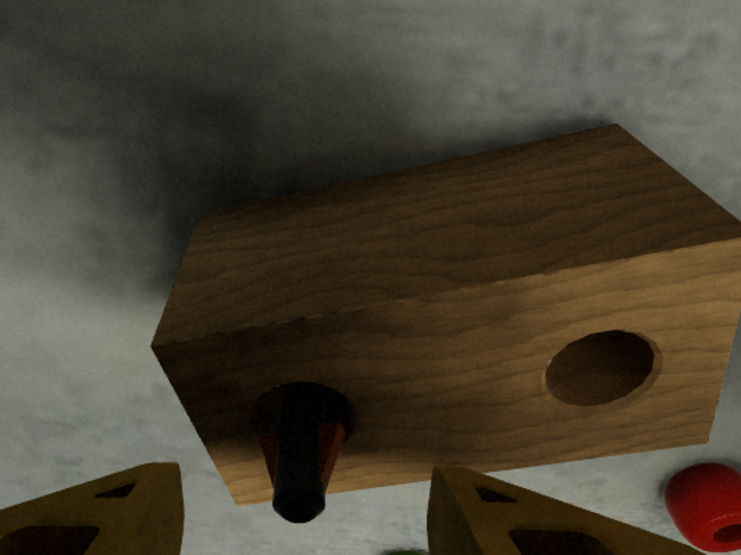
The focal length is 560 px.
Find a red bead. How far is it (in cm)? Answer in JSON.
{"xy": [699, 509], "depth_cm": 18.4}
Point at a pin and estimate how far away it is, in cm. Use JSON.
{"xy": [302, 487], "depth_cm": 9.2}
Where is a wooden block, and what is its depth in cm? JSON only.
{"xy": [533, 313], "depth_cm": 9.4}
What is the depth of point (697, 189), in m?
0.098
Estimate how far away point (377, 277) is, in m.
0.100
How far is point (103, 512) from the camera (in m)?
0.069
